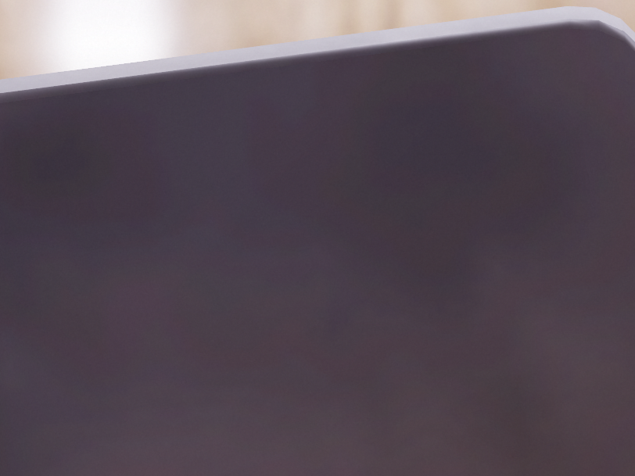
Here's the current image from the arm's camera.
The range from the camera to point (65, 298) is 6.3 cm.
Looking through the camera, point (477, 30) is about 6.2 cm away.
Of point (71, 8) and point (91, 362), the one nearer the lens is point (91, 362).
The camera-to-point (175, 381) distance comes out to 6.2 cm.
